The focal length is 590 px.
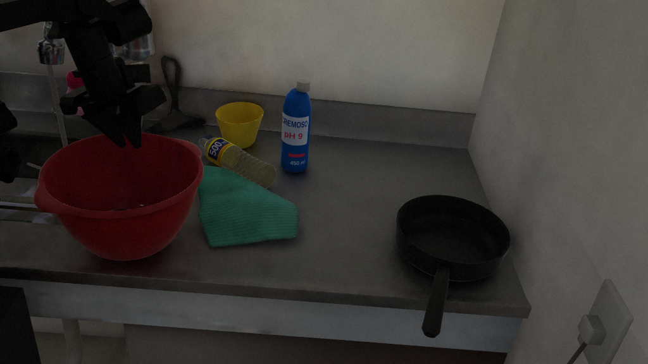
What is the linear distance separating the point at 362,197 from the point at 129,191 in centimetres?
48.0

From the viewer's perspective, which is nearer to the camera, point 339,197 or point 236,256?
point 236,256

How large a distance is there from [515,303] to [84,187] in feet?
2.644

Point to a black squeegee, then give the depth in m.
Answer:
(176,113), 1.442 m

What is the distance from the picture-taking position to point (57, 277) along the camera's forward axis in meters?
1.006

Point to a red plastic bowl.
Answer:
(67, 185)

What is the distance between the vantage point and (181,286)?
1014 millimetres

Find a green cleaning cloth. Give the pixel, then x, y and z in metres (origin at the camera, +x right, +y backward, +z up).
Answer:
(261, 218), at (-0.120, -1.132, -0.069)

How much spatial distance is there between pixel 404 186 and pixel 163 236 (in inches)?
22.38

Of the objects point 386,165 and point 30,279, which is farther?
point 386,165

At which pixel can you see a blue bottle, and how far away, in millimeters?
(296, 126), 1275 millimeters

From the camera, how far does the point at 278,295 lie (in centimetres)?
102.2

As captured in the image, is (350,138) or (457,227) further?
(350,138)

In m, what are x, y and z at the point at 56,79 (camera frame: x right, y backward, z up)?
(-0.646, -1.431, 0.246)

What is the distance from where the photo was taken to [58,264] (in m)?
1.016

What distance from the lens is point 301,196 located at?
1265mm

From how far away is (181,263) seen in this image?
3.446 feet

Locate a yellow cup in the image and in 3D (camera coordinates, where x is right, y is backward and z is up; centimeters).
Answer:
(233, 115), at (-21.9, -144.4, 16.1)

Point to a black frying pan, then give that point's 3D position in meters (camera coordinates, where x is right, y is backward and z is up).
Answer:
(483, 238), at (0.320, -1.189, -0.113)

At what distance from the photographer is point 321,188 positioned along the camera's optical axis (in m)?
1.299

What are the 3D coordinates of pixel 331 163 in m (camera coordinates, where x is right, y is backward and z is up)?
(0.019, -1.390, 0.042)

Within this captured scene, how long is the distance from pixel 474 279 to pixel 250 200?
1.462ft

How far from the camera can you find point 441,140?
1510mm
